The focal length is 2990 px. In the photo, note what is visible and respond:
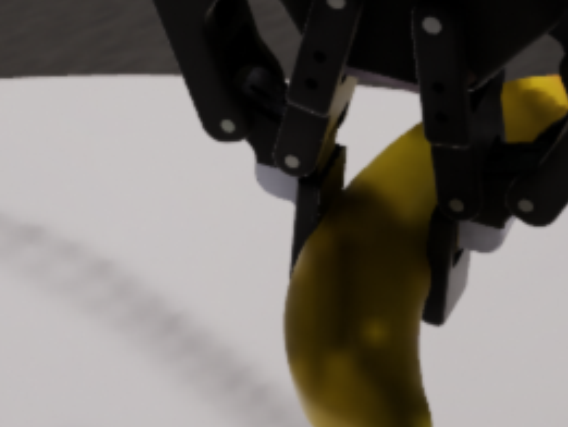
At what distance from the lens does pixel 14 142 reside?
1063 millimetres

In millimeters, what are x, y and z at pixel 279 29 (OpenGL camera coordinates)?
(-4, 153, -2502)

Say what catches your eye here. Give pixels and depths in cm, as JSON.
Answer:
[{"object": "yellow banana", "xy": [375, 399], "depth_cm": 73.9}]

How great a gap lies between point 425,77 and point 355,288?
2.30 inches

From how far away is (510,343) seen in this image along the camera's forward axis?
984 mm

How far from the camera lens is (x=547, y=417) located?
0.955 metres

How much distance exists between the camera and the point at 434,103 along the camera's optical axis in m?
0.750

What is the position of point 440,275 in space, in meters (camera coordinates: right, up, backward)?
(0.041, -0.016, -0.789)

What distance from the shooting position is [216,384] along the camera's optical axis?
3.154 ft

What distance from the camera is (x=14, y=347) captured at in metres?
0.972

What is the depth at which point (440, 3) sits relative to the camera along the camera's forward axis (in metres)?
0.734

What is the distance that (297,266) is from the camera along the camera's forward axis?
30.97 inches

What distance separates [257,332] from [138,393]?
0.165ft
